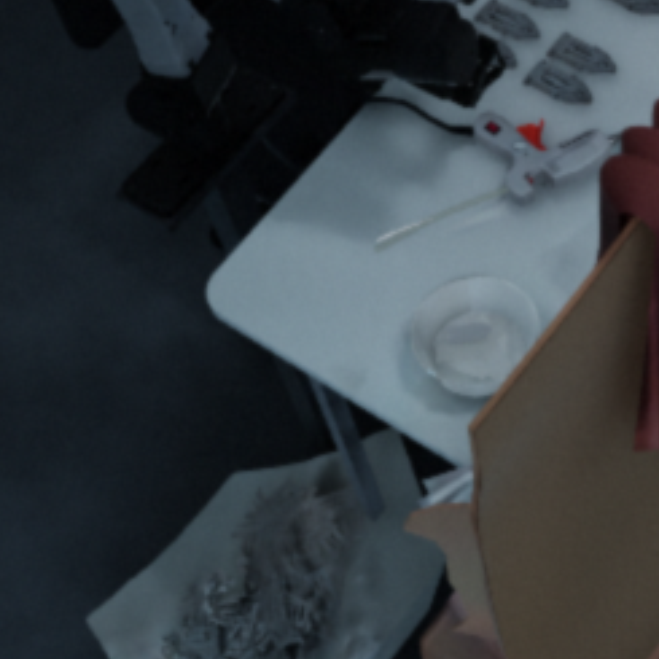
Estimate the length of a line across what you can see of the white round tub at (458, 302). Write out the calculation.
Real size ≈ 11.4 cm
Edge pixels: (436, 376), (510, 282)
Size in pixels = √((510 − 436)² + (376 − 282)²) = 120 px
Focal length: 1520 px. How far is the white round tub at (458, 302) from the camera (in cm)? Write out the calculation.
Distance from the camera = focal length × real size ÷ size in pixels = 1520 × 11.4 ÷ 120 = 144.4 cm
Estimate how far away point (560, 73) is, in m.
1.609
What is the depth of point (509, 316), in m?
1.470
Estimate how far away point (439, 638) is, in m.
1.329
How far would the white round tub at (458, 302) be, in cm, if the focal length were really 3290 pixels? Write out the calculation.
Distance from the camera = focal length × real size ÷ size in pixels = 3290 × 11.4 ÷ 120 = 312.6 cm
